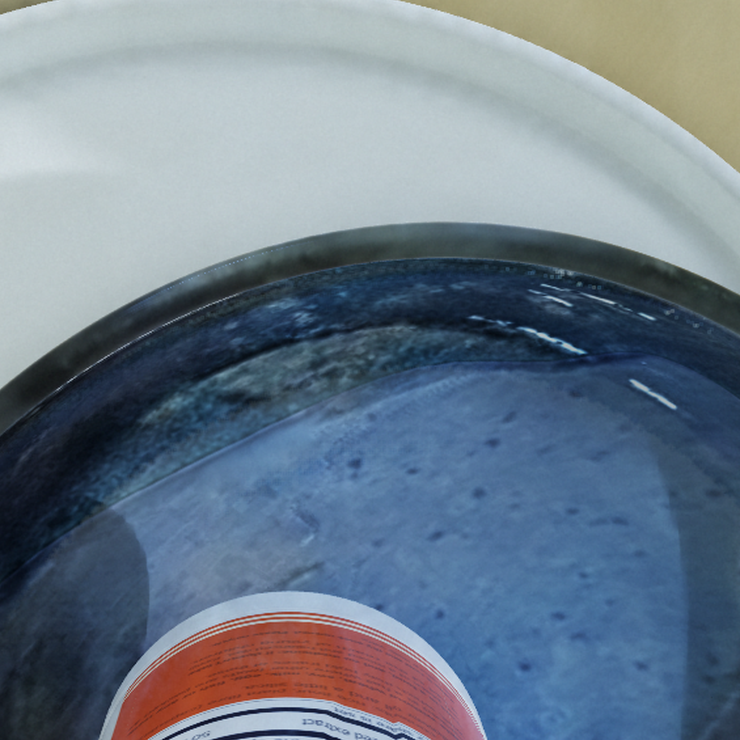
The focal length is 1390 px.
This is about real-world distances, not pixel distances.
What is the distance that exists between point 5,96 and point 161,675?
0.382 ft

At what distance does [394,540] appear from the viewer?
24.1 centimetres

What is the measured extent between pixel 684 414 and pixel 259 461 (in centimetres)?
6.7

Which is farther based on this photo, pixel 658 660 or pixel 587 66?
pixel 587 66

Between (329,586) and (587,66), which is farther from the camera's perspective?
(587,66)

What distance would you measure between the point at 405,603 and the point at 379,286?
7.1 cm

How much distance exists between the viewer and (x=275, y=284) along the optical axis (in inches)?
7.22

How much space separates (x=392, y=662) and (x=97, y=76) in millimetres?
122

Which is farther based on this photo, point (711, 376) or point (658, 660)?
point (658, 660)

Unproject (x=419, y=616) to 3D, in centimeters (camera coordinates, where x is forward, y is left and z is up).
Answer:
(24.6, -0.9, -4.4)

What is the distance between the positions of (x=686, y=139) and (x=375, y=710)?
0.125m

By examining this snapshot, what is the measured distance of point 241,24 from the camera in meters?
0.229

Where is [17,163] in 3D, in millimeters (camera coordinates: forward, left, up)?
(236, 60, 35)

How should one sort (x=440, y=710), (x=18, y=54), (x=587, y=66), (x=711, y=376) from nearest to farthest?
1. (x=440, y=710)
2. (x=711, y=376)
3. (x=18, y=54)
4. (x=587, y=66)

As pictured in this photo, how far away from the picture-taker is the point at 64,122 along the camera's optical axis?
235 mm

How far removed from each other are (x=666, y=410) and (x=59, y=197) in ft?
0.350

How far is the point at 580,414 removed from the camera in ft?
0.735

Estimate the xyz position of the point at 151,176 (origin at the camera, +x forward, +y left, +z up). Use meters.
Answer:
(0.238, 0.037, 0.033)

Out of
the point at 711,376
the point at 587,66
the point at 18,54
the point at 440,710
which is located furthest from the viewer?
the point at 587,66

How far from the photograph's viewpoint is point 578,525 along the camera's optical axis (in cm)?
23.8

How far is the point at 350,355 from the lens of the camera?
0.708 ft

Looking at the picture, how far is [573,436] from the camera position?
0.227m

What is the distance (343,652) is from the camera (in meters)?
0.156
